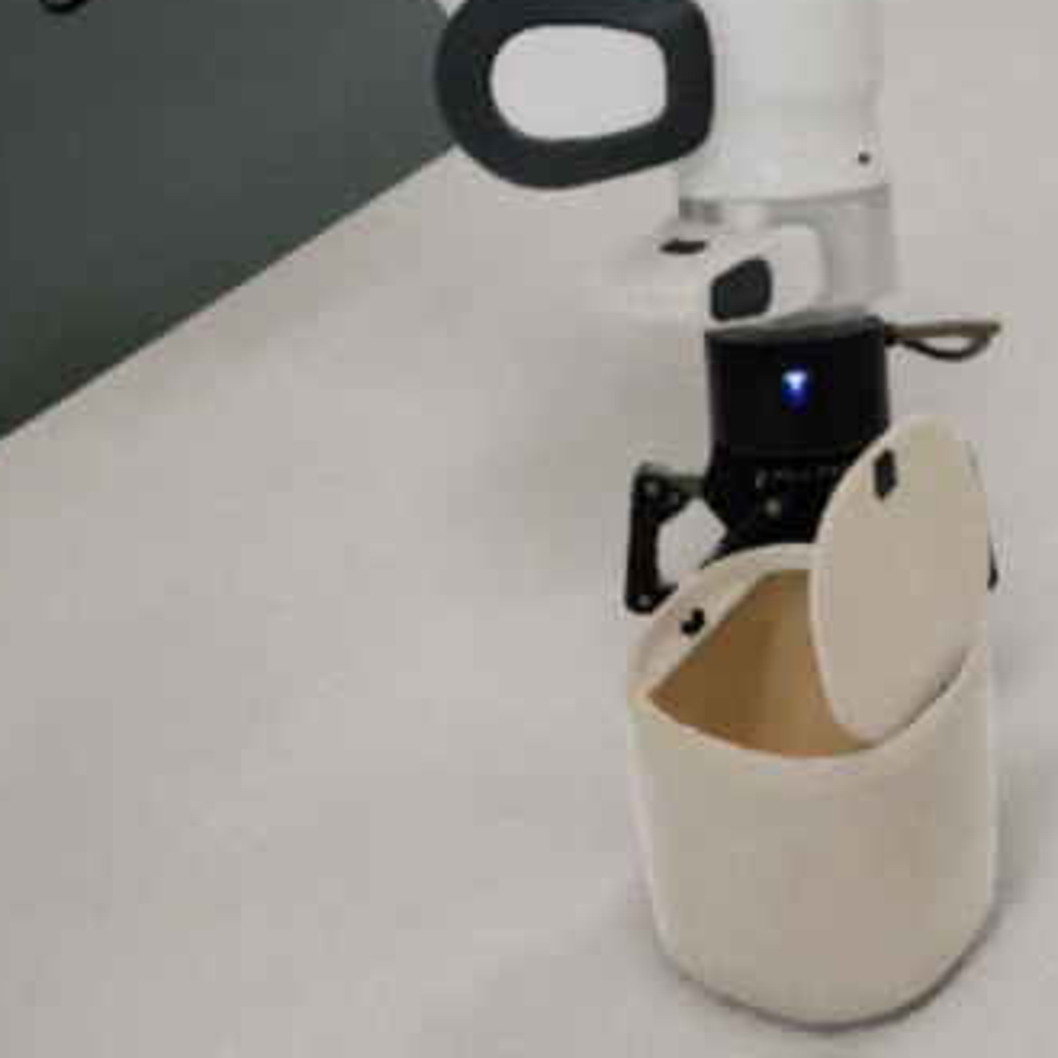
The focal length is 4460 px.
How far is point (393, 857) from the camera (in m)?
1.841
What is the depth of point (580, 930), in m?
1.798
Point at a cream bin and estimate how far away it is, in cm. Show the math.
Location: (795, 670)
Endpoints: (624, 724), (993, 715)
Size in the image = √((993 - 624)² + (724 - 715)²) = 369 px
Real size ≈ 14.2 cm
Depth = focal length · real size / size in the image = 4460 · 14.2 / 369 = 171.6 cm
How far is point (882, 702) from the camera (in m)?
1.660
